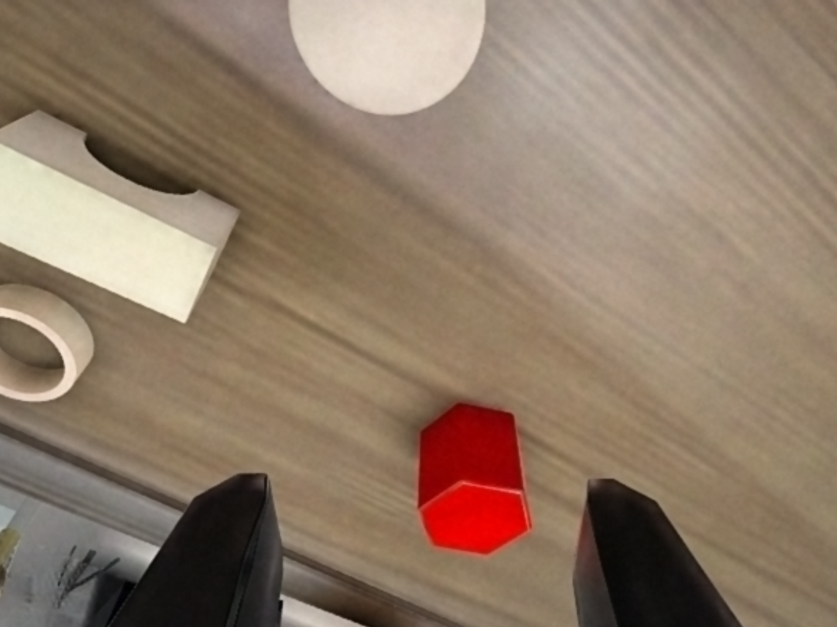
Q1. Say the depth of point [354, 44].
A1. 3.7 in

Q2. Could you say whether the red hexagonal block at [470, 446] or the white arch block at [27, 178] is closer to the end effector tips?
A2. the red hexagonal block

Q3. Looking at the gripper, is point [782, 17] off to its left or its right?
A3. right

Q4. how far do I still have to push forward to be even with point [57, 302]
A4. 4.4 in

